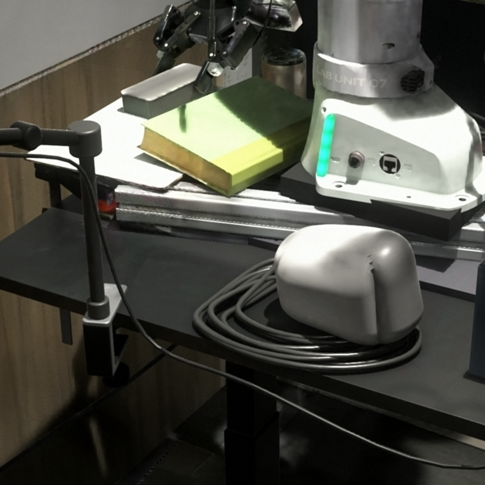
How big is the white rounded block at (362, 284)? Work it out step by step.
True size ≈ 14.0 cm
Edge pixels: (276, 284), (419, 284)
Size in pixels = 419 − 276 = 143 px
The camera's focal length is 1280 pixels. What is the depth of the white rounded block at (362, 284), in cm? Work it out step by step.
Depth = focal length × true size / size in pixels = 1280 × 14.0 / 143 = 125.3 cm
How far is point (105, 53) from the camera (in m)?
2.119
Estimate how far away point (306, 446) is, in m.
2.613
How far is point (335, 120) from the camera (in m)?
1.361
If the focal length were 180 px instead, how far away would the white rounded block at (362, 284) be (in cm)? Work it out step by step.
Depth = focal length × true size / size in pixels = 180 × 14.0 / 143 = 17.6 cm
